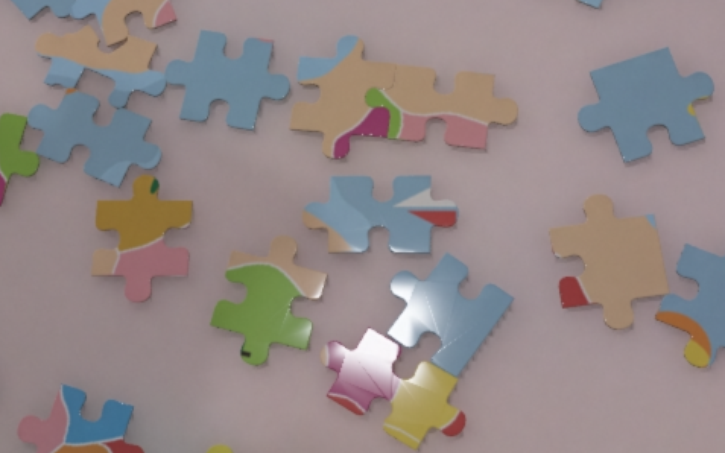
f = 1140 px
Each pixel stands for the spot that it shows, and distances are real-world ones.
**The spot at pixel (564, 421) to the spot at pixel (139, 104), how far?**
about 14.8 cm

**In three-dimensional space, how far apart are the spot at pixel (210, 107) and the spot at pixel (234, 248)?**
about 4.3 cm

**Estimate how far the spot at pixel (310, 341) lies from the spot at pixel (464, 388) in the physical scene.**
about 4.2 cm

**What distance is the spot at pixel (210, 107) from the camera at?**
about 32.5 cm

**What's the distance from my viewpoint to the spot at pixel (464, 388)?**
about 29.9 cm

